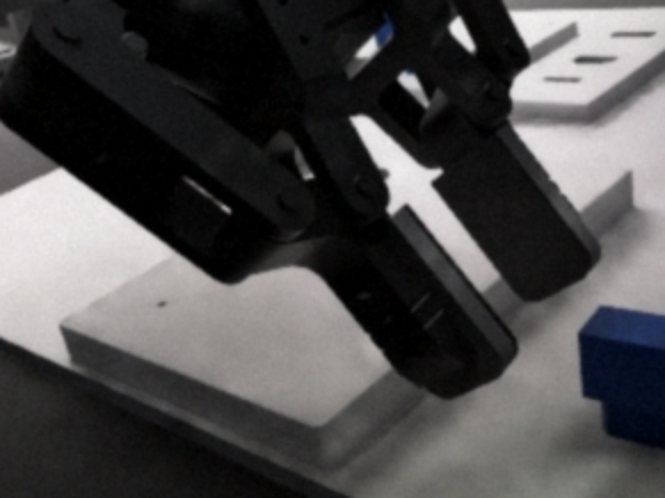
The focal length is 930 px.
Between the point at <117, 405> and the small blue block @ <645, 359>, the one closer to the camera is the small blue block @ <645, 359>.
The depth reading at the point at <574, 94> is 383 millimeters.
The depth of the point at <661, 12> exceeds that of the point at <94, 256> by 160 millimeters.
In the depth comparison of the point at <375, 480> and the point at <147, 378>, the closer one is the point at <375, 480>.
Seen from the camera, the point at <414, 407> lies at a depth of 224 millimeters.
